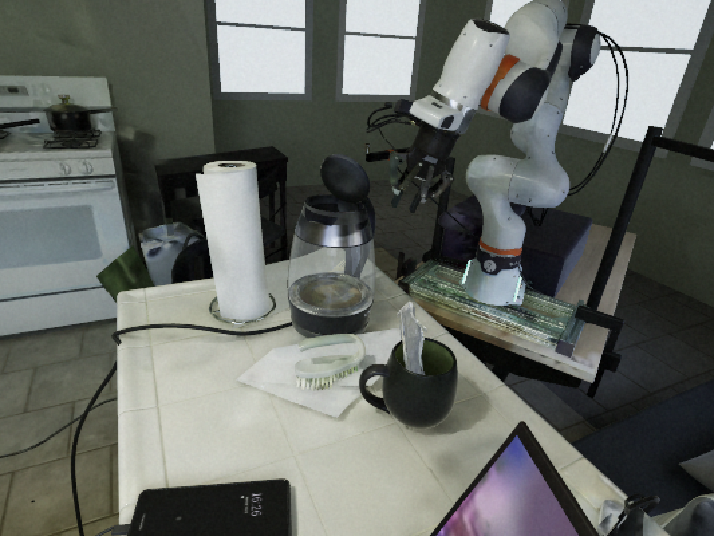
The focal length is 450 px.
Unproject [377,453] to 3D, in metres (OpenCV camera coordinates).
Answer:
(0.027, 0.246, 0.591)

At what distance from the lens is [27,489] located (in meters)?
1.496

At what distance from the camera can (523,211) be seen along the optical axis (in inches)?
63.90

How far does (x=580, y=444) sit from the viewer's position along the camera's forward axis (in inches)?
50.28

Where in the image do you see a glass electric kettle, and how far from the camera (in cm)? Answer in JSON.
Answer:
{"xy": [336, 235], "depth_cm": 71.1}

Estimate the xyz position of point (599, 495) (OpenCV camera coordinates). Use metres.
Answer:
(0.301, 0.282, 0.557)

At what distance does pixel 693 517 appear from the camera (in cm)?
65.9

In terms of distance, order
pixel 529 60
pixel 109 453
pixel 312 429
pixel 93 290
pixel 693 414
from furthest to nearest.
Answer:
pixel 93 290
pixel 109 453
pixel 693 414
pixel 529 60
pixel 312 429

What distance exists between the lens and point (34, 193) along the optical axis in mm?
1956

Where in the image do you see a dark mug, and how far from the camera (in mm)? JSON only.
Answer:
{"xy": [413, 398], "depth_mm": 584}

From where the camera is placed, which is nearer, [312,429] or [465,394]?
[312,429]

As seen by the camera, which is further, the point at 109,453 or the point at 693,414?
the point at 109,453

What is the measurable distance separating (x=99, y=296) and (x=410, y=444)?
2.178 metres

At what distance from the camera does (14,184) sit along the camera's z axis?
1.937 meters

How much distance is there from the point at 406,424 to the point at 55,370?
2.026m

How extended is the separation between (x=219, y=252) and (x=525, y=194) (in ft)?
2.459

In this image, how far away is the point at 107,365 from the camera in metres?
2.071

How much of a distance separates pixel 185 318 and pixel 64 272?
5.664 feet

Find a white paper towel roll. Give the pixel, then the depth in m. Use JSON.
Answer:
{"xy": [235, 257], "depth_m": 0.783}

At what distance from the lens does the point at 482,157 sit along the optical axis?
1.162m
